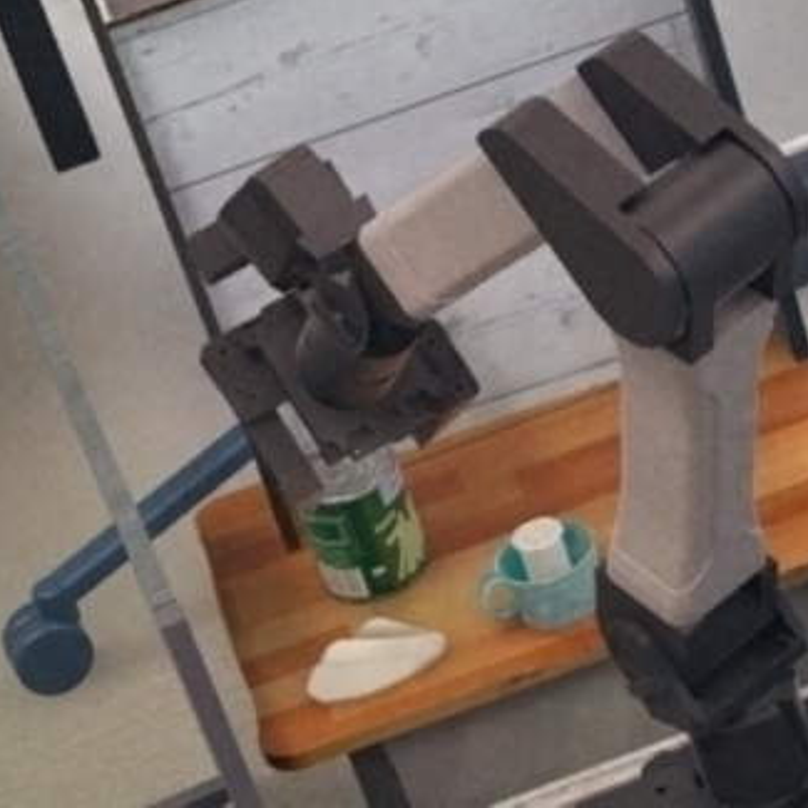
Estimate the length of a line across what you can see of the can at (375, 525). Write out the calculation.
Physical span ≈ 6.5 cm
Opposite edges: (311, 549), (415, 511)
Apparent span = √((415 - 311)² + (549 - 511)²) = 111 px
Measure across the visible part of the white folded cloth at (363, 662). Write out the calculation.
Physical span ≈ 7.7 cm
Opposite edges: (308, 690), (427, 630)
Apparent span = √((427 - 308)² + (690 - 630)²) = 133 px
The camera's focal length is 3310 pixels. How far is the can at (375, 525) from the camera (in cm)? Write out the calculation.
Depth = focal length × physical span / apparent span = 3310 × 6.5 / 111 = 193.8 cm
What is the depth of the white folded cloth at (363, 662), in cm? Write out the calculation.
Depth = focal length × physical span / apparent span = 3310 × 7.7 / 133 = 191.6 cm
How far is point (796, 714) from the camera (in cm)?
165.6
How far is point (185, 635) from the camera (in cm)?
167.7
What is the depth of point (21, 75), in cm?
373.5
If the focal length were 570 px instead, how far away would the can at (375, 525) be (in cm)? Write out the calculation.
Depth = focal length × physical span / apparent span = 570 × 6.5 / 111 = 33.4 cm
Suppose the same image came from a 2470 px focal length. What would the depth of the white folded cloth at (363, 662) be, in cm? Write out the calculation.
Depth = focal length × physical span / apparent span = 2470 × 7.7 / 133 = 143.0 cm
